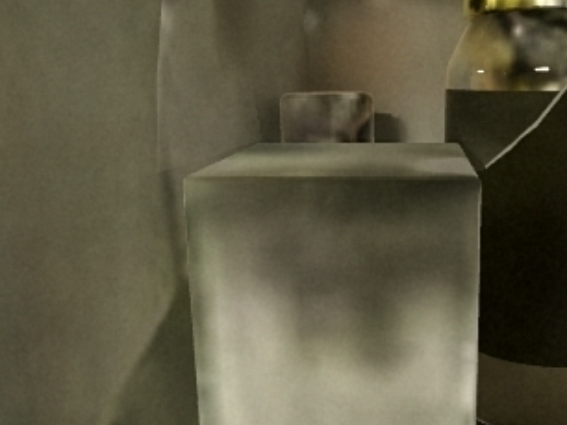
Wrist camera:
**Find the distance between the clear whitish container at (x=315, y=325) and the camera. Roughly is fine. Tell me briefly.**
In this image, the depth of the clear whitish container at (x=315, y=325) is roughly 8 cm.

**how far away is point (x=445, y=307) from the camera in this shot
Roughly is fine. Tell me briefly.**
The range from the camera to point (x=445, y=307) is 8 cm.

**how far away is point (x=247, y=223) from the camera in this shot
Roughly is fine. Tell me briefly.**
The distance from the camera to point (x=247, y=223) is 8 cm.

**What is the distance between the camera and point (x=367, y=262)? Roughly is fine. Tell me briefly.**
The camera is separated from point (x=367, y=262) by 8 cm.

